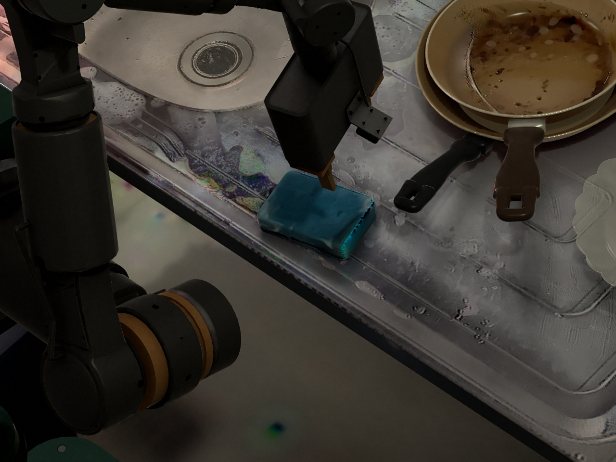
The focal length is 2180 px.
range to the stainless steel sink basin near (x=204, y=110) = 2.40 m
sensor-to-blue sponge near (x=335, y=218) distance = 2.23 m
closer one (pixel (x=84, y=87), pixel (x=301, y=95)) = pixel (x=84, y=87)
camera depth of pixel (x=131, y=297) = 1.89 m
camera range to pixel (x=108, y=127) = 2.40 m
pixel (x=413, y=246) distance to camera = 2.23 m
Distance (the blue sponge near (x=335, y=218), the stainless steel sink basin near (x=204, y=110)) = 0.25 m
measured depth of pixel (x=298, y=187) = 2.27 m
